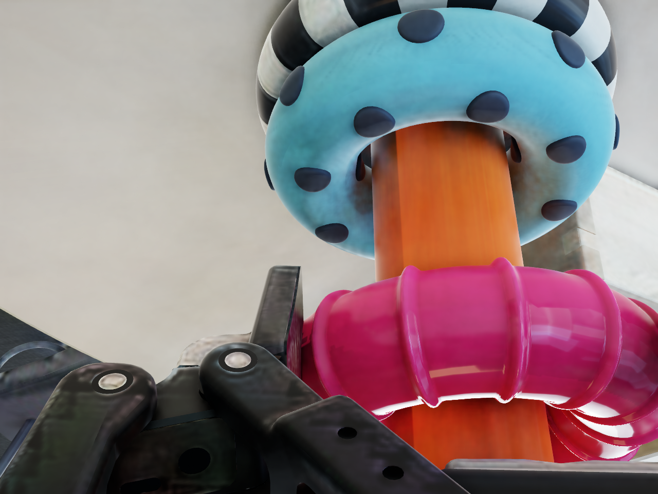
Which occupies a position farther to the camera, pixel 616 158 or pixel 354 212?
pixel 616 158

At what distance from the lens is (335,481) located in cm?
8.8

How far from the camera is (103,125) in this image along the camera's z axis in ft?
0.882

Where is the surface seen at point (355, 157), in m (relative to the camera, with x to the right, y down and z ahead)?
(0.007, -0.024, 0.203)

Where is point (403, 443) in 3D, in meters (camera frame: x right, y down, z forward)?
(0.009, 0.024, 0.093)

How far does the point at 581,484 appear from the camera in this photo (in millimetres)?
96

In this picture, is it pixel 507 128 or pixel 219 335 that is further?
pixel 507 128

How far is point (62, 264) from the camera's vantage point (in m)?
0.352

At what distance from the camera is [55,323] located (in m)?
0.405

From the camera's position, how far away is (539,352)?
0.465ft

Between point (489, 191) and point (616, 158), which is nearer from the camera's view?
point (489, 191)

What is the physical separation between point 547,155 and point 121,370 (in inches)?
4.98

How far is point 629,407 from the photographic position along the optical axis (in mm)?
155

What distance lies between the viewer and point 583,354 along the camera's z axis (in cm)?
14.4

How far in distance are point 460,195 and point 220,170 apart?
125mm

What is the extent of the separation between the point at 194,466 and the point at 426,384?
0.048m

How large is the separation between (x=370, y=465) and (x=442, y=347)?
57 millimetres
